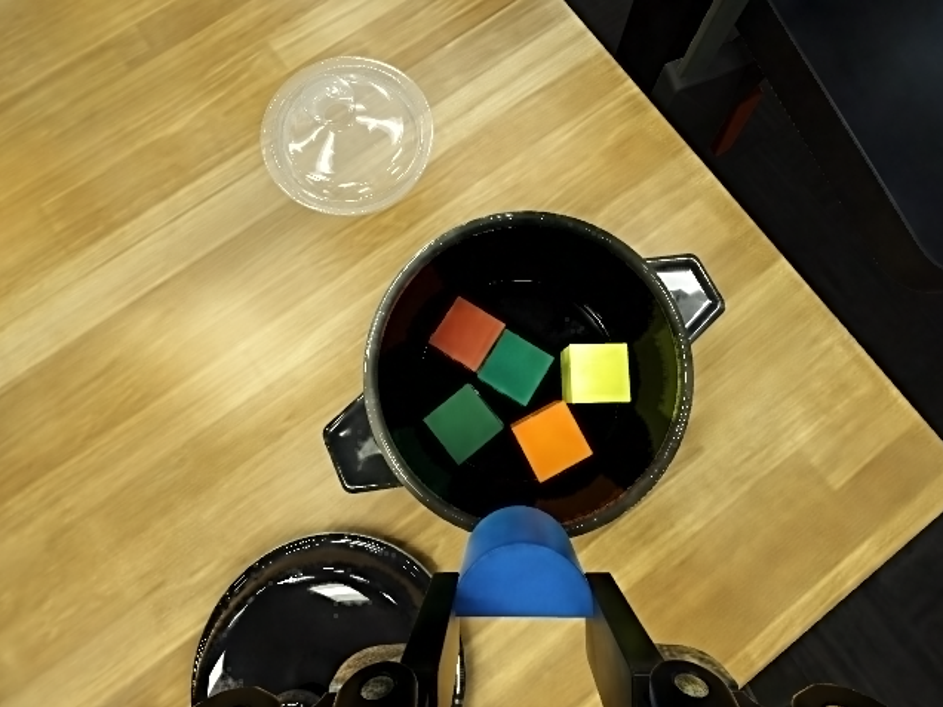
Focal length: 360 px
What's the clear round lid located at (352, 154)'s width, in cm?
9.2
How wide must the gripper open to fit around the orange block located at (547, 435), in cm?
2.6
Does the yellow block located at (586, 375) have a width larger than 2 cm?
Yes.
For a 1.7 cm opening, is the blue block located at (540, 577) narrow enough?
No.
Please work out how wide the green block located at (519, 378) is. (in cm)
2.5
Who is nearer to the camera, the green block located at (519, 378) or the clear round lid located at (352, 154)?
green block
